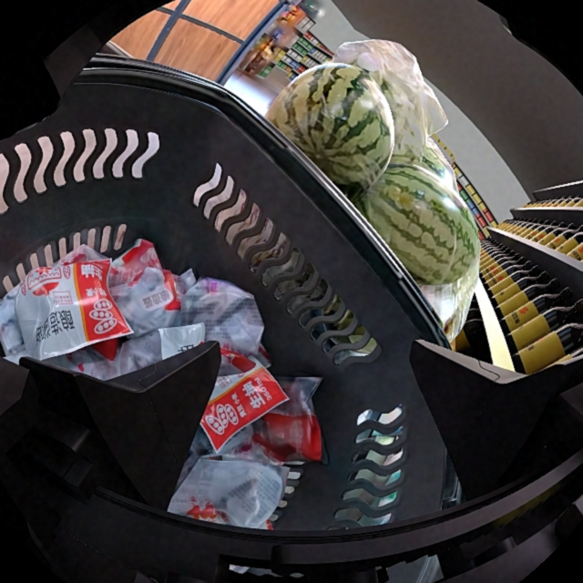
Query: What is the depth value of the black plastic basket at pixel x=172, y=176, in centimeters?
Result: It's about 26.3 centimeters away.
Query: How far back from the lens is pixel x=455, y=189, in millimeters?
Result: The camera is 484 millimeters from pixel x=455, y=189.
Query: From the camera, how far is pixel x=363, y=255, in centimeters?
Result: About 23.3 centimeters from the camera.
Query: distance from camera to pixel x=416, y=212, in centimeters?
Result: Somewhere near 40.1 centimeters.
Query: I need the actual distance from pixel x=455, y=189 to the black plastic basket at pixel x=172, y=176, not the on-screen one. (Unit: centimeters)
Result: ~58.7 centimeters
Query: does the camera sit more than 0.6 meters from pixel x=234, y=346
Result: no
